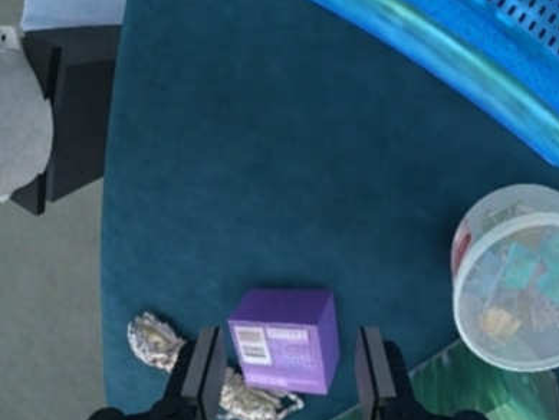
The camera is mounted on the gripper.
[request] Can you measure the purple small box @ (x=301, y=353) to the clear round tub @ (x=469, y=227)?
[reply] Going straight from the purple small box @ (x=301, y=353) to the clear round tub @ (x=469, y=227) covers 14.3 centimeters.
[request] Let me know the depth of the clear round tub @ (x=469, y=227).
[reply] The photo places the clear round tub @ (x=469, y=227) at a depth of 24.5 centimeters.
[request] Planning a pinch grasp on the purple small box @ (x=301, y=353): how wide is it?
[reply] A grasp on the purple small box @ (x=301, y=353) requires a jaw opening of about 8.4 centimeters.
